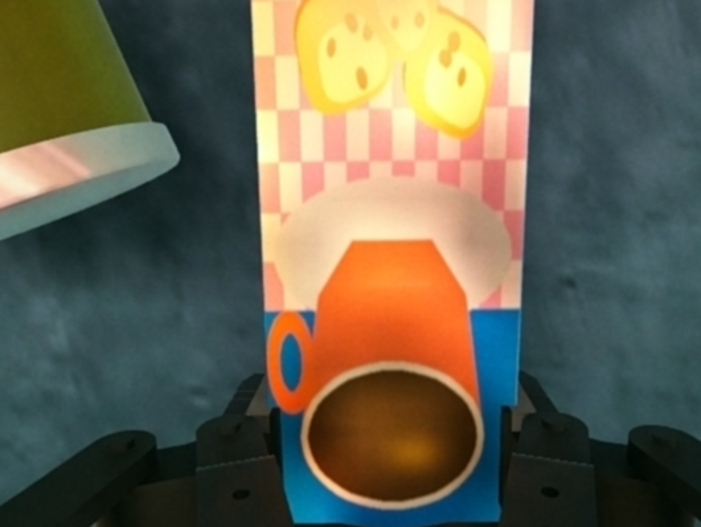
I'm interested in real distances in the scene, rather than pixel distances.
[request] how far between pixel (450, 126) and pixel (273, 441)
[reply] 7.2 cm.
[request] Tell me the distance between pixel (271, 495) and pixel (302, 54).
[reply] 7.5 cm.
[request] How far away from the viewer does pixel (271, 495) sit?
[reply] 8.3 cm.
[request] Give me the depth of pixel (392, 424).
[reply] 12.3 cm.
